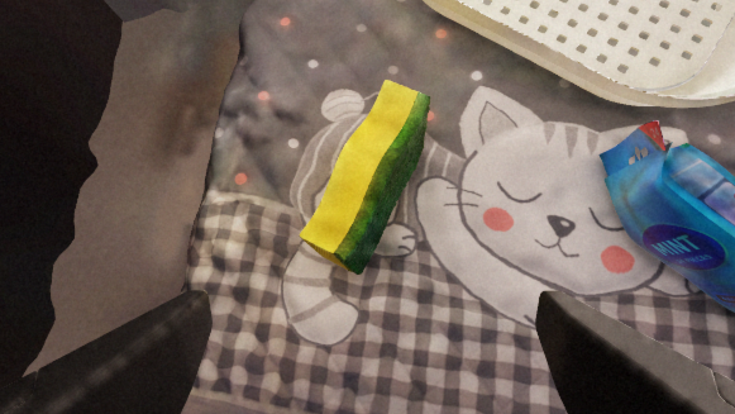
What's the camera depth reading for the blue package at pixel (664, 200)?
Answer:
~21.3 cm
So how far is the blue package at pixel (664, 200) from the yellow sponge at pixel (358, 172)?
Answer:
~15.8 cm
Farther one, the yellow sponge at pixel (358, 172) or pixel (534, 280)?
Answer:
Pixel (534, 280)
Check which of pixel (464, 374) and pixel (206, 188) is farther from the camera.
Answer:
Pixel (206, 188)
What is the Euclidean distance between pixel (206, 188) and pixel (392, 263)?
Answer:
~15.3 cm
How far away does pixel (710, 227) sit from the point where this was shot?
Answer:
~20.1 cm
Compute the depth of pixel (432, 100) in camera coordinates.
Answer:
~31.2 cm
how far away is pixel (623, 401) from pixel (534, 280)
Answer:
~21.5 cm
